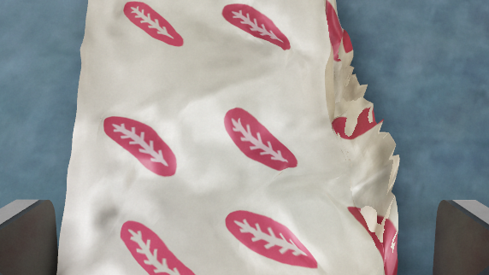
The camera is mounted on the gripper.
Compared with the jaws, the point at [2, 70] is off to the left.
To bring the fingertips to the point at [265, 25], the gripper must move 0.005 m to the right, 0.051 m up and 0.041 m forward.
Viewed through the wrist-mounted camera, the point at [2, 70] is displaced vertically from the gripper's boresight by 0.038 m up.
